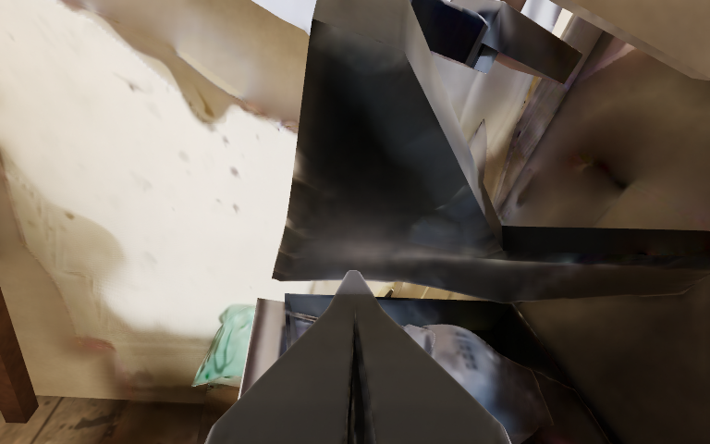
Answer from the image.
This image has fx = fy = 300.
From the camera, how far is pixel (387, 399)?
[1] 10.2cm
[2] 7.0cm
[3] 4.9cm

[3]

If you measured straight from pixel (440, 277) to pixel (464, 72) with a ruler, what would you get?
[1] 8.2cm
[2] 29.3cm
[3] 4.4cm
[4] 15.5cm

[2]

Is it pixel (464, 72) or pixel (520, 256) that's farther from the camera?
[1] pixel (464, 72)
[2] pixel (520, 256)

[1]

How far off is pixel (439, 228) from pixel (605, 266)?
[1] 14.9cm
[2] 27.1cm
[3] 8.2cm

[1]

